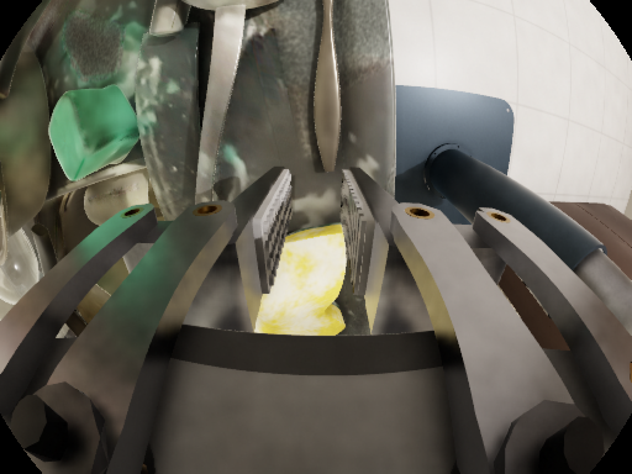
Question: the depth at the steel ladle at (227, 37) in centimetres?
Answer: 8.0 centimetres

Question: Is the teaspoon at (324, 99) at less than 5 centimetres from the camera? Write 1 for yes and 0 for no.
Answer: 0

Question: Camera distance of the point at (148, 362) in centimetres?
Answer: 1.6 centimetres

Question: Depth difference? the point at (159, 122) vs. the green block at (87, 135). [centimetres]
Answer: 3.2 centimetres

